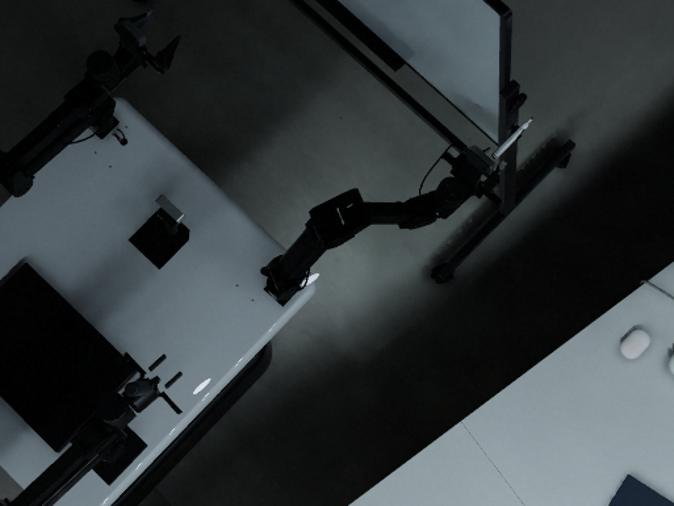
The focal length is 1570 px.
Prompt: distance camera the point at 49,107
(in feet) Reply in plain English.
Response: It's roughly 15.0 feet from the lens.

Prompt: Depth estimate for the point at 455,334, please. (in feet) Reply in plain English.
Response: 14.1 feet or so.

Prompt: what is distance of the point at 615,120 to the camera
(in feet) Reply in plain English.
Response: About 14.5 feet.

